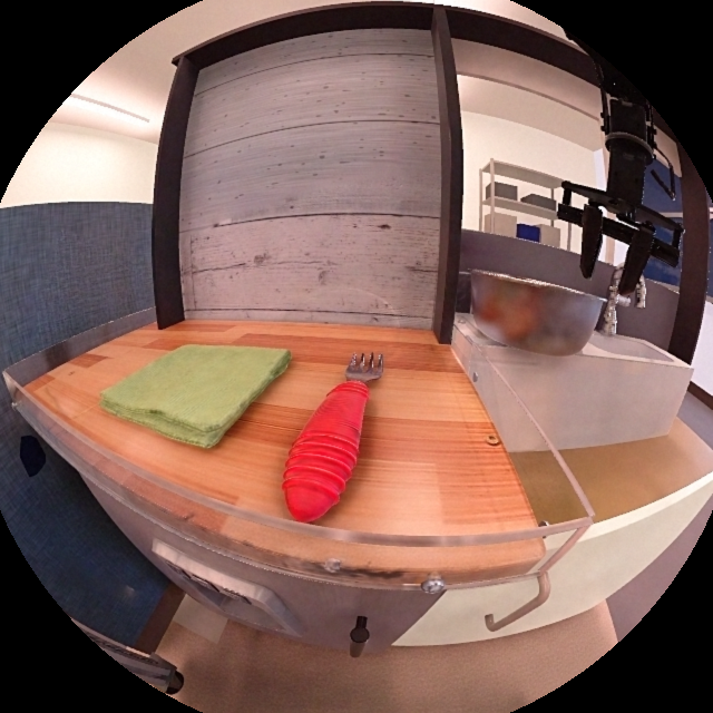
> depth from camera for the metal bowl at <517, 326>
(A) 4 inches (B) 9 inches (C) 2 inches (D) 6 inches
D
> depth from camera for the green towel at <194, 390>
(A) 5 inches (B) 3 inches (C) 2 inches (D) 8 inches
A
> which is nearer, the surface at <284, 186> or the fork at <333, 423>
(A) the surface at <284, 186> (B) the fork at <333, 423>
B
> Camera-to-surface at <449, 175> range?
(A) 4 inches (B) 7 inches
B
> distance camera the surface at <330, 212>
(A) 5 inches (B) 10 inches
B
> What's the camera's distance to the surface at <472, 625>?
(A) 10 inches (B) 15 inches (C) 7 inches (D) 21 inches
C
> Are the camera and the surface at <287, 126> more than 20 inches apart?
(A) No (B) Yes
A
